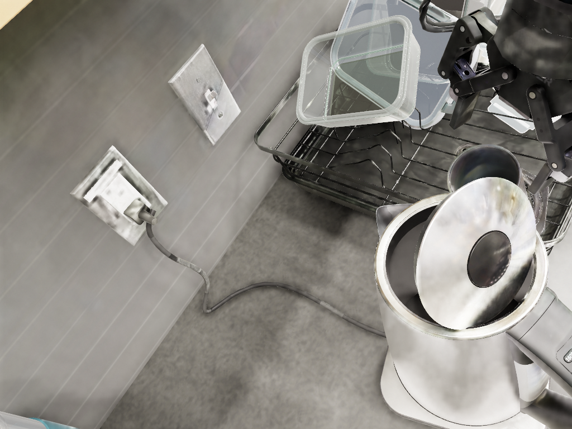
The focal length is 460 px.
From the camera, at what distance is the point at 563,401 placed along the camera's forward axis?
0.385 metres

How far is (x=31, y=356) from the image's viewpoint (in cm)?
50.2

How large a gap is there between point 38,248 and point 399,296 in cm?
37.9

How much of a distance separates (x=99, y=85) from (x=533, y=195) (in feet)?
1.541

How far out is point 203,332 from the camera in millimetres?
645

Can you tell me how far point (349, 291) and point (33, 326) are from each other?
37.2 cm

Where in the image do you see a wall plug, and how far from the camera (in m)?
[136,208], 0.522 m

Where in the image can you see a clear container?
(353, 94)

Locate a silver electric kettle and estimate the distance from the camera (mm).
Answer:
(473, 363), 329 mm

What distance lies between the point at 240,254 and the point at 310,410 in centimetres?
25.1

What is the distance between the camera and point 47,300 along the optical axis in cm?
49.5

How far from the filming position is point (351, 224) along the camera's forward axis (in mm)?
659

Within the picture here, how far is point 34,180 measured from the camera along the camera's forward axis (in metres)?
0.443

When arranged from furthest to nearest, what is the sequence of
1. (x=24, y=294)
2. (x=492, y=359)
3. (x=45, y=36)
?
(x=24, y=294)
(x=45, y=36)
(x=492, y=359)

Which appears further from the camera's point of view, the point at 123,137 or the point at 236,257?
the point at 236,257

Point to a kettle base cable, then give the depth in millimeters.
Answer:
[197,269], 601 millimeters

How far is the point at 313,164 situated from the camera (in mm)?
575

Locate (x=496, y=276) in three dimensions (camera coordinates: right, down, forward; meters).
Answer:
(0.135, 0.040, 0.295)

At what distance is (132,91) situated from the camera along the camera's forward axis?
49.4cm

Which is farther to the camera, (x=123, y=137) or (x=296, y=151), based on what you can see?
(x=296, y=151)

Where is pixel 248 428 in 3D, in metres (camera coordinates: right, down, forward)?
(-0.045, 0.258, 0.552)
